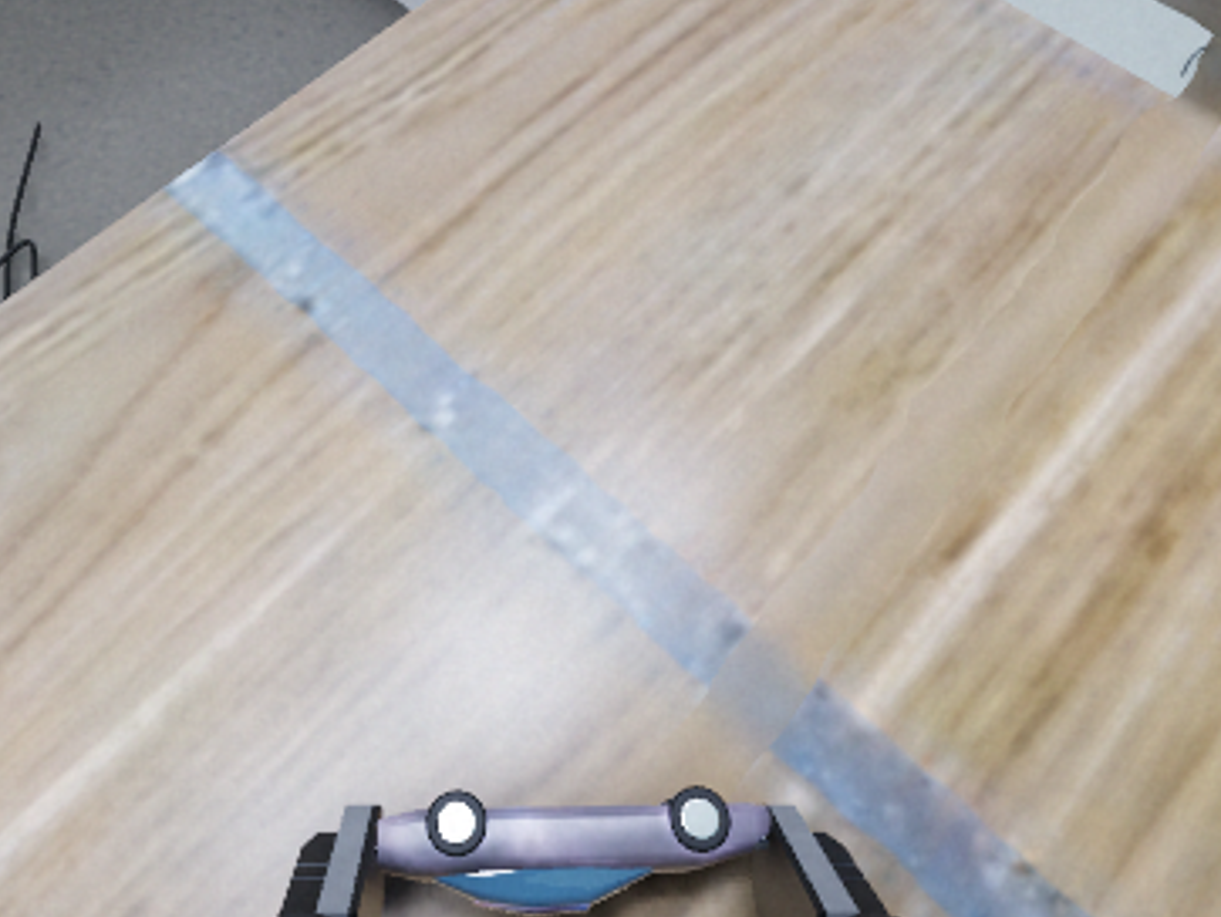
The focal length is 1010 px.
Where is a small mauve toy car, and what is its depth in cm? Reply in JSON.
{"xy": [521, 864], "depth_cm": 17.7}
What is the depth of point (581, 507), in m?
0.24
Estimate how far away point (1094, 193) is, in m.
0.28
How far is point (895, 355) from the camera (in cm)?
25.4
